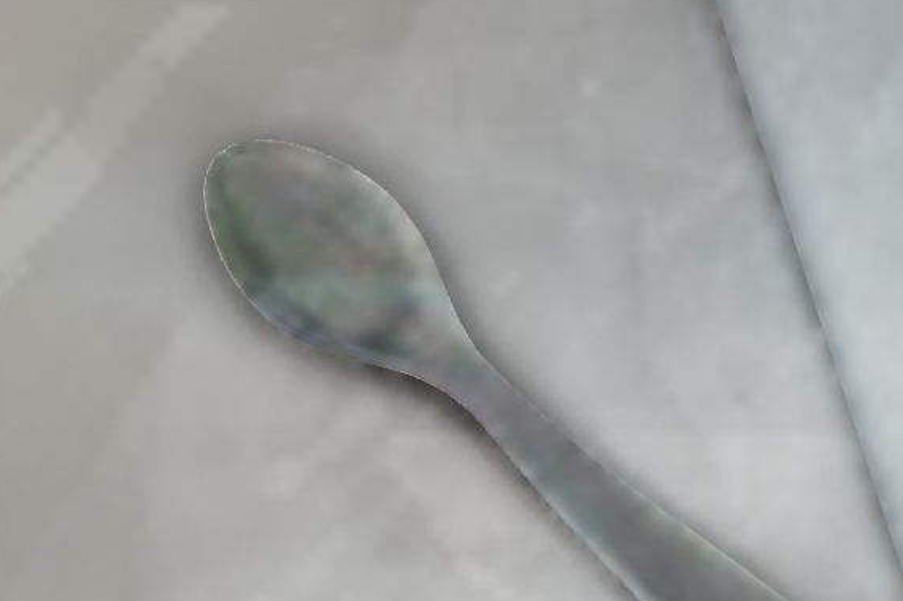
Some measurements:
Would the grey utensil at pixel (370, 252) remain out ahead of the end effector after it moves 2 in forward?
yep
